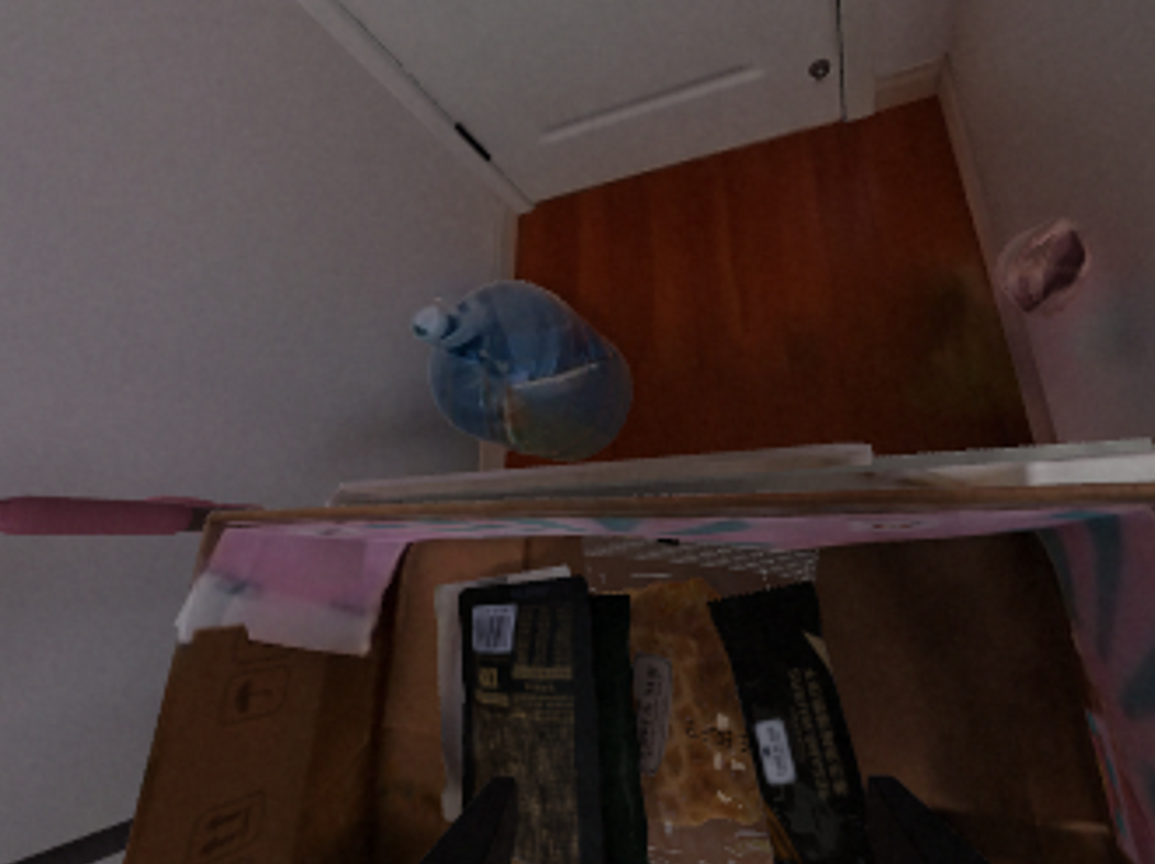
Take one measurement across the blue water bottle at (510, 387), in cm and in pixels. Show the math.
True size ≈ 26.4 cm
Opposite edges: (492, 444), (544, 290)
Apparent size = √((544 - 492)² + (444 - 290)²) = 163 px
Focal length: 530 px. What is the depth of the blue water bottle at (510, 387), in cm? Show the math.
Depth = focal length · true size / apparent size = 530 · 26.4 / 163 = 85.8 cm
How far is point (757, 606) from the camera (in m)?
0.19
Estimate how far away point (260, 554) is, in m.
0.23
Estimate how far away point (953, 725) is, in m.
0.19
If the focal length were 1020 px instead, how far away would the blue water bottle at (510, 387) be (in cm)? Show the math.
Depth = focal length · true size / apparent size = 1020 · 26.4 / 163 = 165.2 cm
